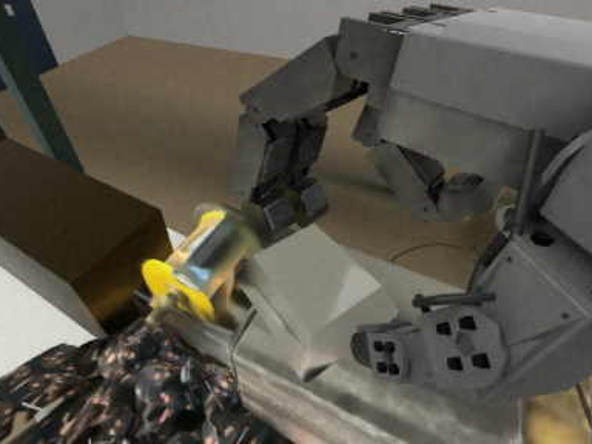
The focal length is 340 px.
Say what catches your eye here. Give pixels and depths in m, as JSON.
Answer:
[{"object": "dark brown box", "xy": [40, 242], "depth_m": 0.230}, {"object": "grey rectangular block", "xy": [284, 287], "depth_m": 0.168}]

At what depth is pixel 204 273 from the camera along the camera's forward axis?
0.660 ft

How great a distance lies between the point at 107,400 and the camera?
0.219 metres

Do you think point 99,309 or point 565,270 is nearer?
point 565,270

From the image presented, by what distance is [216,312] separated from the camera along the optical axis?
0.697 ft

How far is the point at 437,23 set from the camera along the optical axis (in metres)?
0.112

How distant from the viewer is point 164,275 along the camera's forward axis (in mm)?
190

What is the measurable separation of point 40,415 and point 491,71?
305 mm

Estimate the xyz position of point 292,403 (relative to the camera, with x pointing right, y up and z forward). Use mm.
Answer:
(-3, -106, 198)

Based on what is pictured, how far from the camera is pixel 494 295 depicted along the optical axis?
0.285 feet

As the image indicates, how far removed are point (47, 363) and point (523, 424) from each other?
12.19 inches

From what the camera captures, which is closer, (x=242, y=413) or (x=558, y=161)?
(x=558, y=161)

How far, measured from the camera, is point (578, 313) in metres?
0.070

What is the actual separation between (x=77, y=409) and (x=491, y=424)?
0.252 metres

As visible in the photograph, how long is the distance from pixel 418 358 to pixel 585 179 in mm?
71

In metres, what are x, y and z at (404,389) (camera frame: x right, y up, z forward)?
(0.057, -0.090, 0.187)

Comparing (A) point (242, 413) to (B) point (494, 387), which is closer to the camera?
(B) point (494, 387)

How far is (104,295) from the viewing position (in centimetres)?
23.9
